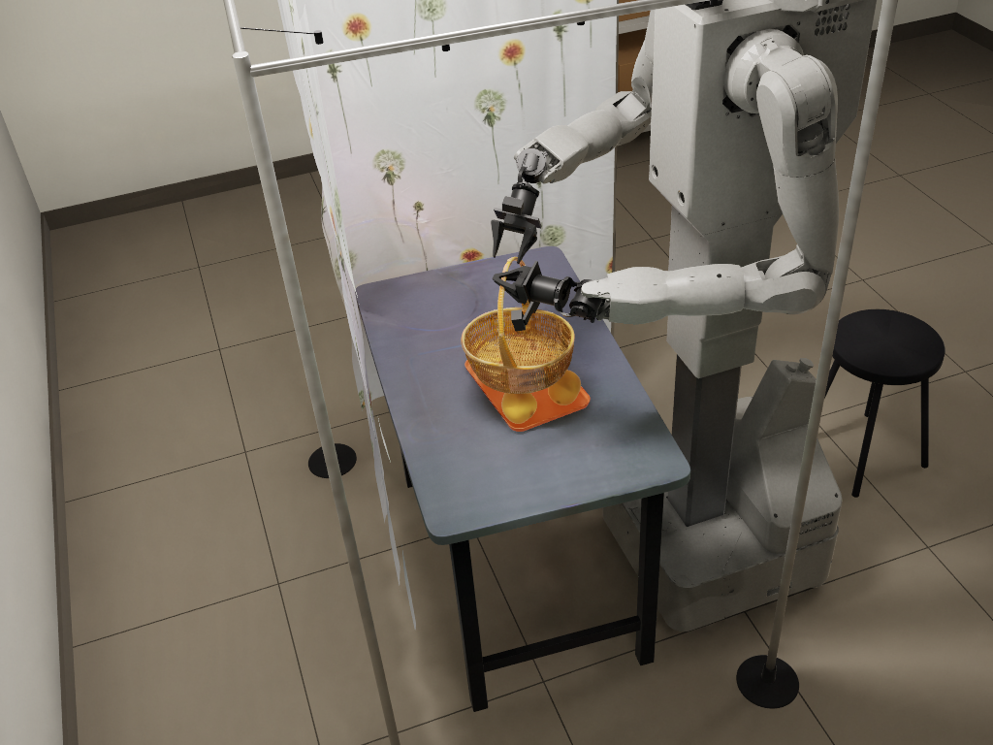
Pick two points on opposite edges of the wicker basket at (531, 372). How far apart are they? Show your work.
Physical size ~ 26.4 cm
Edges: (469, 323), (565, 373)
Size in pixels = sqrt((565 - 469)**2 + (373 - 323)**2) = 108 px
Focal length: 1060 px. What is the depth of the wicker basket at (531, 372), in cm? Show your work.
Distance = focal length * physical size / size in pixels = 1060 * 26.4 / 108 = 259.1 cm
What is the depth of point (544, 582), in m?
3.062
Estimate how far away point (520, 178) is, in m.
2.311
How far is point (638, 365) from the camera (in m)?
3.781
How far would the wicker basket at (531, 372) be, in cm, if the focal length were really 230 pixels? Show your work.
Distance = focal length * physical size / size in pixels = 230 * 26.4 / 108 = 56.2 cm
